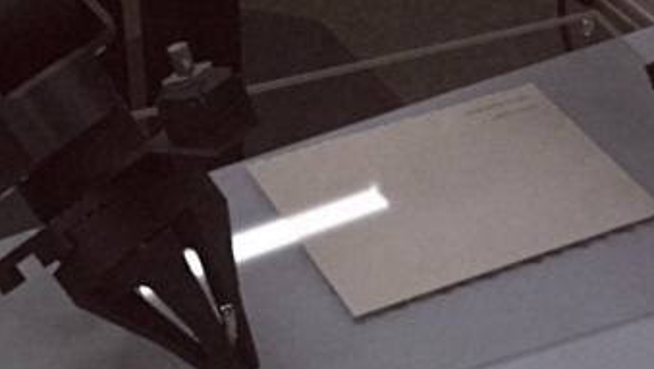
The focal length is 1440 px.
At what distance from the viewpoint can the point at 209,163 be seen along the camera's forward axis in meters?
0.535

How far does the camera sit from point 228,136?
0.528m

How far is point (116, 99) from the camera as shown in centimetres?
59.4

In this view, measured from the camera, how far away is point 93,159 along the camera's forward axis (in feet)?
1.889
